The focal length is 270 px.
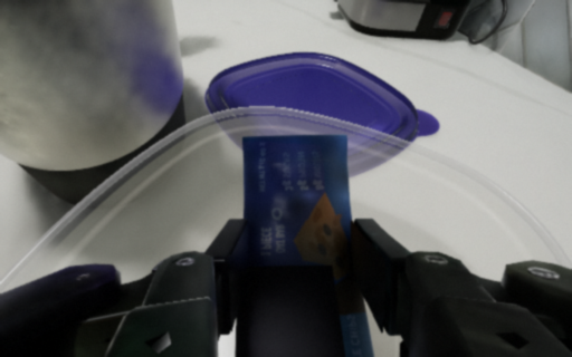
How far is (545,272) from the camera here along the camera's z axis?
2.11 inches

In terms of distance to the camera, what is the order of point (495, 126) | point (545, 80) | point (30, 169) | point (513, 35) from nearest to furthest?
point (30, 169), point (495, 126), point (545, 80), point (513, 35)

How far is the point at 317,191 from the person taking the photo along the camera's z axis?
0.11 m

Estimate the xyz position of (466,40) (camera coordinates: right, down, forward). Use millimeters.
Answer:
(270, -207, 407)

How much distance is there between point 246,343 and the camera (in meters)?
0.09

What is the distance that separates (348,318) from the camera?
89 millimetres

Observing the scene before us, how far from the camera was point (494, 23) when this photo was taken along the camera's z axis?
0.38m

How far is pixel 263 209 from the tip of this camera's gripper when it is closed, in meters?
0.02

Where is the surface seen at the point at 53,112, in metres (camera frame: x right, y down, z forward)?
(-0.082, -0.023, 0.095)

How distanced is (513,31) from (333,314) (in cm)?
46.1

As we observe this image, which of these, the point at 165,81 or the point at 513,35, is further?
the point at 513,35

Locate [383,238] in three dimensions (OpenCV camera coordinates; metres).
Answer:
(0.029, 0.018, 0.082)

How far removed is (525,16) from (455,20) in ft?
0.26

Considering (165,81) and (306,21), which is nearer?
(165,81)

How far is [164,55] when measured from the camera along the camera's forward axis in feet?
0.43

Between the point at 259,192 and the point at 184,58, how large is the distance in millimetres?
240

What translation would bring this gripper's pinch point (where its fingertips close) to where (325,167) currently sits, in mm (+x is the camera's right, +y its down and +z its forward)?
(12, -29, 9)

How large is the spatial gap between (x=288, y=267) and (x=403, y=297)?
0.04 meters

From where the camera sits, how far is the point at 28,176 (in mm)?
166

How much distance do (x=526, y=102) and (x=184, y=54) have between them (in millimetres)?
371

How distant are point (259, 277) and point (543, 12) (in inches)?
18.14

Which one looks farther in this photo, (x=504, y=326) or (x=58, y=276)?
(x=58, y=276)

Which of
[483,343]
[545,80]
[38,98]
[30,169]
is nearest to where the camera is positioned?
[483,343]

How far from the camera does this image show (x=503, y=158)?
22.1cm

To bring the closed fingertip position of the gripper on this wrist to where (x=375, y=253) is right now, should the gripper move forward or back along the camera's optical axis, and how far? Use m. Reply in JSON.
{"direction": "back", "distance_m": 0.032}

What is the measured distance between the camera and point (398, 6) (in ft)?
1.15

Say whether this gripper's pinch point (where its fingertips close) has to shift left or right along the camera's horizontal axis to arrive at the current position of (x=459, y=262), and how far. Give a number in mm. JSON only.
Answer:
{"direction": "right", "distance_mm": 32}
